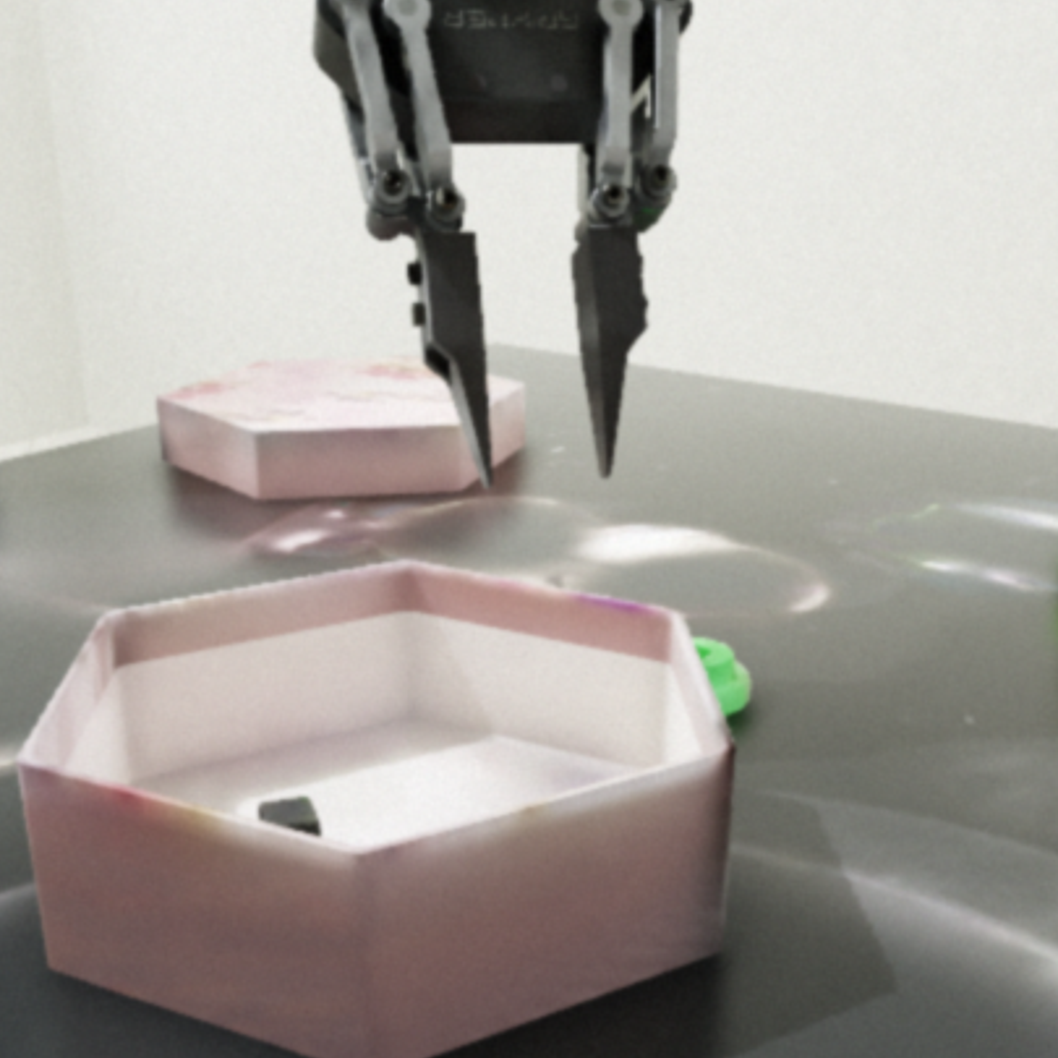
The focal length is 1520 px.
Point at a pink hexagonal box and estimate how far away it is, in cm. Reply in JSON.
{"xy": [450, 813], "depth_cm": 35.0}
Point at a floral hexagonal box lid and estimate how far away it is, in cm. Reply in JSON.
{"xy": [236, 437], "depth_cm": 58.6}
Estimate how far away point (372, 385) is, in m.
0.651
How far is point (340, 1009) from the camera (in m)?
0.262
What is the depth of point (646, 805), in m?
0.278
